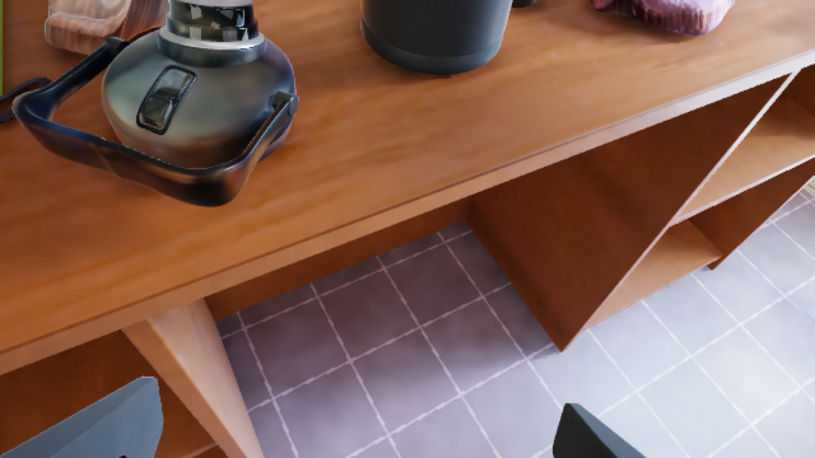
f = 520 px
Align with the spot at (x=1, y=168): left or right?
Left
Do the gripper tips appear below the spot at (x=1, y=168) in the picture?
Yes
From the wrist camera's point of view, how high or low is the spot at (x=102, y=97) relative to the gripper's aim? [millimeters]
Up 8 mm
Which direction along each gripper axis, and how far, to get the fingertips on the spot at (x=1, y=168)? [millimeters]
Left 267 mm, then down 38 mm, then forward 265 mm
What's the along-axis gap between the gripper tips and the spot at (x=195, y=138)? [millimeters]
248 mm
